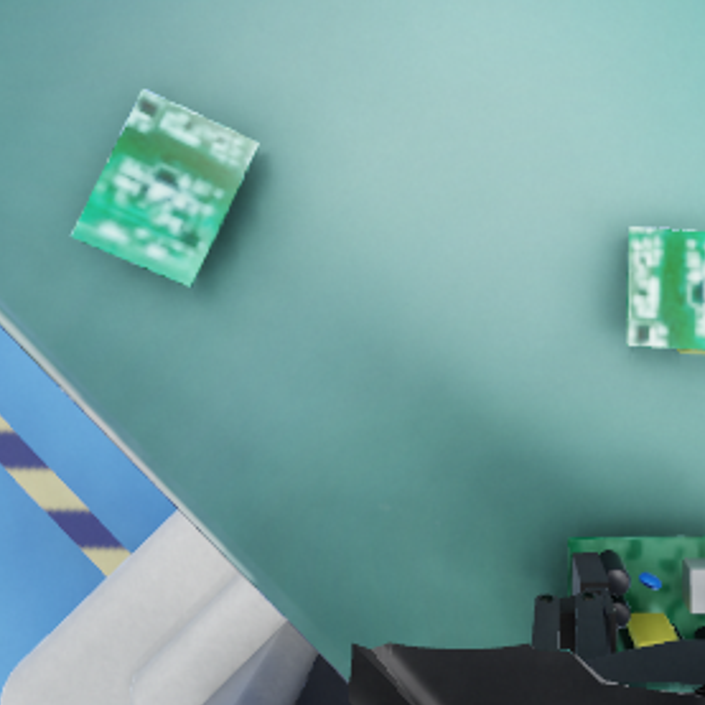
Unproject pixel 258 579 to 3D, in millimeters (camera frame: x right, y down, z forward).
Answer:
(-24, 68, 228)

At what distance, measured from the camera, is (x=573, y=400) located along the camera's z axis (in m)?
0.200

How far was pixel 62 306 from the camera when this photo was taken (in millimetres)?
234

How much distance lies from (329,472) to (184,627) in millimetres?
632

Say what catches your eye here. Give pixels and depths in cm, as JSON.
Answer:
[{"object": "circuit board", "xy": [176, 161], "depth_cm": 20.3}]

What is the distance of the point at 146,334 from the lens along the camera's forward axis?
0.229 metres

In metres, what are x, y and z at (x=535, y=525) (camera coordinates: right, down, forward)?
(0.061, 0.054, 0.207)

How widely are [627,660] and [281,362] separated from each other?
13.2cm

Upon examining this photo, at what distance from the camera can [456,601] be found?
0.705 ft

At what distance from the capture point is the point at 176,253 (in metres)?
0.207

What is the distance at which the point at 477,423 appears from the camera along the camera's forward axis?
208mm

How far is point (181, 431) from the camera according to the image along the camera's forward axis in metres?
0.229

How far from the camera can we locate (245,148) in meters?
0.201
